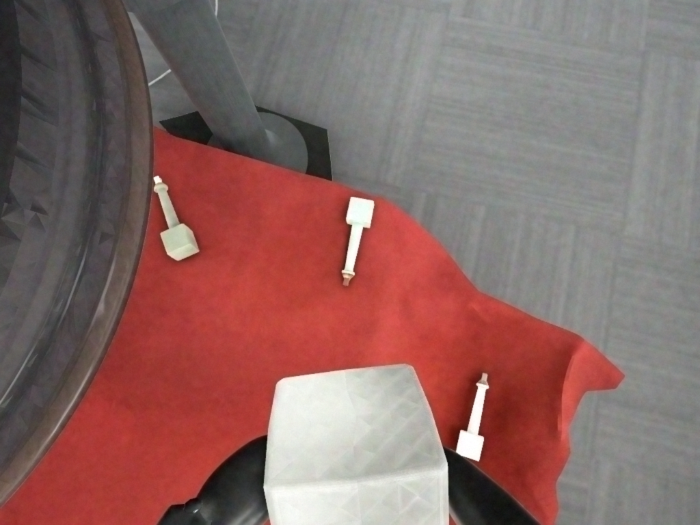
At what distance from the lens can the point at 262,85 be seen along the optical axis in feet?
3.782

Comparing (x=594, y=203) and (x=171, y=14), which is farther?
(x=594, y=203)

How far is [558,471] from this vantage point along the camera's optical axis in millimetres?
751

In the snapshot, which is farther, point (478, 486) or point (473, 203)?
point (473, 203)

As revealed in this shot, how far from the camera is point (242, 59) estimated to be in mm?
1171

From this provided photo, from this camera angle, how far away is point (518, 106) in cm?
111.8

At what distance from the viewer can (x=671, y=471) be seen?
3.053 feet

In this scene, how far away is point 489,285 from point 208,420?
2.154 feet

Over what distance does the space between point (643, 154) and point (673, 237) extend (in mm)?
210

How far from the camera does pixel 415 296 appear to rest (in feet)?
2.691

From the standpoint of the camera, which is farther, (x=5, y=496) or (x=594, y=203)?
(x=594, y=203)

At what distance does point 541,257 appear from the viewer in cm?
103.5

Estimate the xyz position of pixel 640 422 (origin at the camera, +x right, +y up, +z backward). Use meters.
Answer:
(0.615, -0.338, -0.953)

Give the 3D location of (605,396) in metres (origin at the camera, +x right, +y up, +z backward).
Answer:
(0.549, -0.287, -0.966)

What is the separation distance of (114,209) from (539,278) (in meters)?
0.979

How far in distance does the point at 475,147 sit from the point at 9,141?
3.444ft

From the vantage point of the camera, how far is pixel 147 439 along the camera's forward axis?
0.719 m
